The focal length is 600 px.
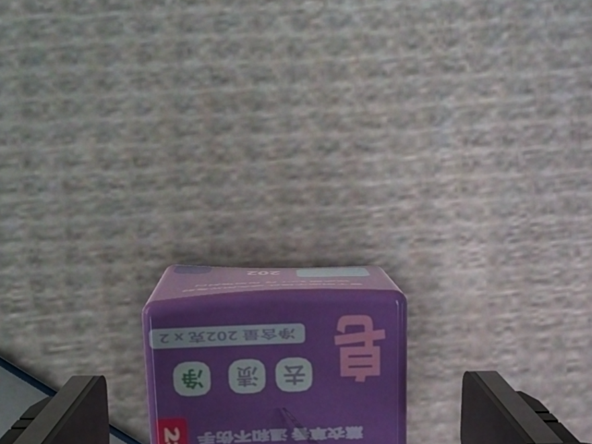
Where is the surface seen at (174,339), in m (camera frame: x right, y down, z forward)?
(-0.031, 0.030, 0.150)

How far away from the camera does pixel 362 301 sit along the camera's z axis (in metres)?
0.150

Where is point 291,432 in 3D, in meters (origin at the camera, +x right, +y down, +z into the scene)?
(-0.001, 0.055, 0.155)

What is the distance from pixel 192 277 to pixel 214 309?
0.025 metres

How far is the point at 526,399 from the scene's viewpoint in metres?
0.134

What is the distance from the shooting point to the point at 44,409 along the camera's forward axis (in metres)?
0.120

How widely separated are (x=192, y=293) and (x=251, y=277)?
0.070 ft

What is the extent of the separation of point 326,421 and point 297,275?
0.042 meters

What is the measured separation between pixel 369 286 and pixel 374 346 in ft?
0.051

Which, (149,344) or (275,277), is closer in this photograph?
(149,344)

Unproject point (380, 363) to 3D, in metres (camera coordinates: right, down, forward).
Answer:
(0.022, 0.036, 0.152)

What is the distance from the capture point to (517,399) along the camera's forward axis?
12.4cm

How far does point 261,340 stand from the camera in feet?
0.495

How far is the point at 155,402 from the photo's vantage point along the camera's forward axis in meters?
0.152

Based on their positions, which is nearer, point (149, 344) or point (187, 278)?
point (149, 344)

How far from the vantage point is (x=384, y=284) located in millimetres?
159

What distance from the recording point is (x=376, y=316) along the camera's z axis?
0.494ft

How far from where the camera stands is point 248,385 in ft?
0.501

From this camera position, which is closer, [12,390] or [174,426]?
[174,426]

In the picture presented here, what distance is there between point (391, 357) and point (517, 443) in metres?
0.045
